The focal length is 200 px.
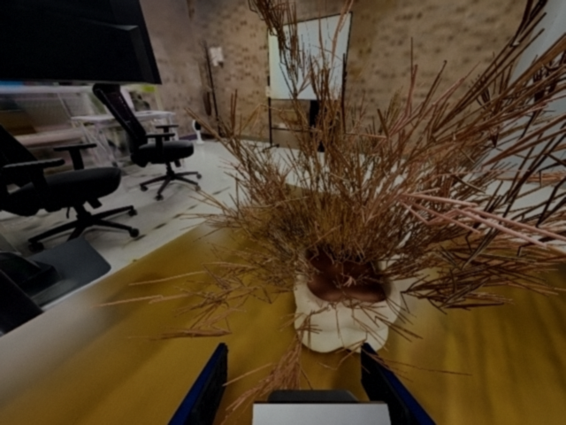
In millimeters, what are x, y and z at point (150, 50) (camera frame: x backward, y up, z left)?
(-528, 422, 344)

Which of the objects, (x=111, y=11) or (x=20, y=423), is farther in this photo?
(x=111, y=11)

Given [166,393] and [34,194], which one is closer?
[166,393]

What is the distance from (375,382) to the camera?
4.50 inches

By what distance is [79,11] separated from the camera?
1.285ft

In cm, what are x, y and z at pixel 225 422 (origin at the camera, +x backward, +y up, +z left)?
(-16.8, -17.4, 4.7)

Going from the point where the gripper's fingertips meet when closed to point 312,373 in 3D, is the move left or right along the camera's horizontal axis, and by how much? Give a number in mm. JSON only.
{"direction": "right", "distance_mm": 21}

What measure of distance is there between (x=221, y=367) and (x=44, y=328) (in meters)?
0.27

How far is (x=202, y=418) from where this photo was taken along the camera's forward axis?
0.09 metres

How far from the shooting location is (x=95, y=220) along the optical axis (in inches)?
60.33

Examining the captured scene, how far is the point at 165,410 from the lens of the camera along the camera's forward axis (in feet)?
0.57

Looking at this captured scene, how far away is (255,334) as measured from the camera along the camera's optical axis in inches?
8.98

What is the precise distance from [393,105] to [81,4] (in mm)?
615

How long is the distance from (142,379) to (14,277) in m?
0.44

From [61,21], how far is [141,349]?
56.9 cm

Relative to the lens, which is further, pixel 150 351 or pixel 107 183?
pixel 107 183

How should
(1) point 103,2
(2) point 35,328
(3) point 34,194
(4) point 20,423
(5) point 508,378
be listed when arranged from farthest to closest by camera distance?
(3) point 34,194
(1) point 103,2
(2) point 35,328
(5) point 508,378
(4) point 20,423

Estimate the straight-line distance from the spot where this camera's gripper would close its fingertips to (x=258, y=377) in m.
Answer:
0.09

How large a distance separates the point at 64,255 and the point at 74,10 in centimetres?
54.0

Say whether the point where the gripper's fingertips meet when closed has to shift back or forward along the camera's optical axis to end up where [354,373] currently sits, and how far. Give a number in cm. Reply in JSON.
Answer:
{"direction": "forward", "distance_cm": 6.0}

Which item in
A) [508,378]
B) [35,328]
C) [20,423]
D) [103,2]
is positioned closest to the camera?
[20,423]

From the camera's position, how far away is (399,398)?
93 millimetres

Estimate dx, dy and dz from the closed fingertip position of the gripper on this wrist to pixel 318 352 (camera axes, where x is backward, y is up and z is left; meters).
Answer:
(-0.075, -0.044, -0.030)

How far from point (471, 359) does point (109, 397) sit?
0.35 meters

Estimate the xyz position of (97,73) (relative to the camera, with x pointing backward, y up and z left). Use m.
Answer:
(-0.420, 0.287, 0.384)

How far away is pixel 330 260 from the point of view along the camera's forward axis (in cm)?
23.0

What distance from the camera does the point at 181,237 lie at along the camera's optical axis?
1.243 feet
